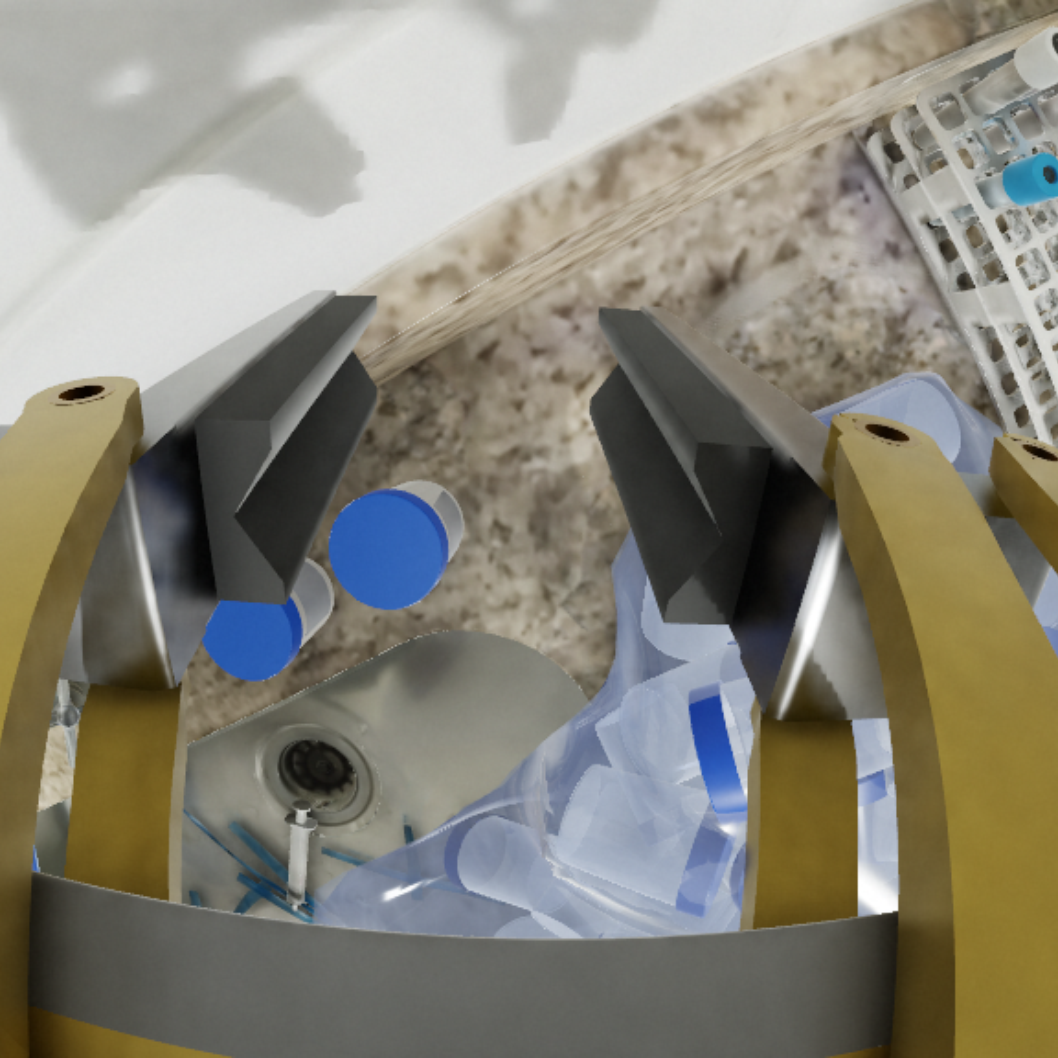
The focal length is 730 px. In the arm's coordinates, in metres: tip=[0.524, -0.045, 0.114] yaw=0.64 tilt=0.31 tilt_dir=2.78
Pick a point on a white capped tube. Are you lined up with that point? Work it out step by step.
White capped tube: at (1007, 90)
Spot straight below the gripper: (558, 365)
Gap right in the picture ≈ 0.159 m
Gap up in the picture ≈ 0.115 m
Picture right, in the arm's axes = (cos(yaw), sin(yaw)) = (cos(0.64), sin(0.64)) = (0.802, 0.597)
Picture up, in the arm's axes = (-sin(yaw), cos(yaw)) = (-0.597, 0.802)
Move = gap right × picture right + gap up × picture up = 0.159 × (0.802, 0.597) + 0.115 × (-0.597, 0.802) = (0.059, 0.187) m
Goal = tip + move = (0.524, -0.045) + (0.059, 0.187) = (0.583, 0.142) m
Length of the move = √(0.059² + 0.187²) = 0.196 m
Lined up (within 0.02 m)? 0.196 ≥ 0.02, so no
